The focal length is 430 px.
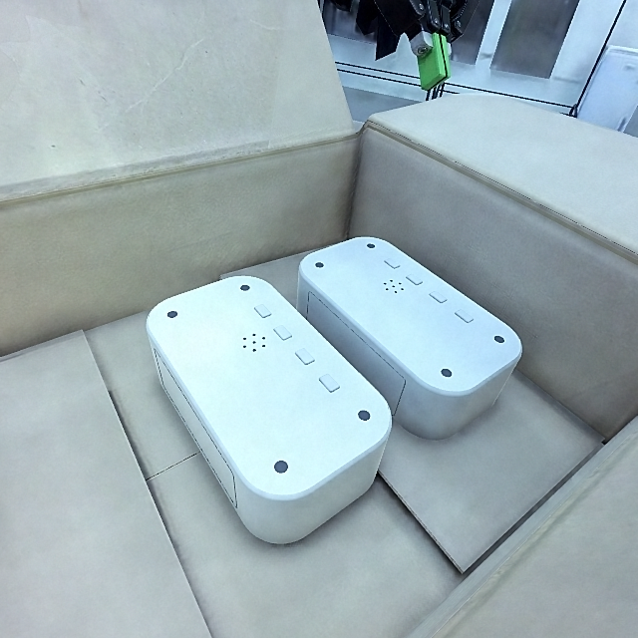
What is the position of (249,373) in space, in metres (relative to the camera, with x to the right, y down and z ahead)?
(-0.033, 0.026, 0.206)

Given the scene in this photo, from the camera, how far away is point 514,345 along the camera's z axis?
0.235 metres

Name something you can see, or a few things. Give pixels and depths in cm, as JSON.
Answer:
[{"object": "small white clock", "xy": [247, 424], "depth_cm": 18.6}]

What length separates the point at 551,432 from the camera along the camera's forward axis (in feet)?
0.815

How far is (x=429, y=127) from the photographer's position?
11.84 inches

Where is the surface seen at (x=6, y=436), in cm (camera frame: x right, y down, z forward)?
(-15.9, 5.9, 22.0)

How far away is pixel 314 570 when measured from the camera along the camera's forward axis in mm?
190

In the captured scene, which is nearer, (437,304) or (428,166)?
(437,304)

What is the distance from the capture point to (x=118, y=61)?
0.238m

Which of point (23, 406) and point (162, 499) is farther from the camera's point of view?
point (23, 406)

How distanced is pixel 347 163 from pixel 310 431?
226 millimetres

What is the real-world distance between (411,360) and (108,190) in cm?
18.9

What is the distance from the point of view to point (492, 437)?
0.241 meters

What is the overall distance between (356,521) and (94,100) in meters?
0.256

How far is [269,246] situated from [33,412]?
0.187m

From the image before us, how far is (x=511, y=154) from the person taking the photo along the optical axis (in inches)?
10.68

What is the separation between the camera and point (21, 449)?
21.6 cm

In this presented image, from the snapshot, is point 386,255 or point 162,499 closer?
point 162,499
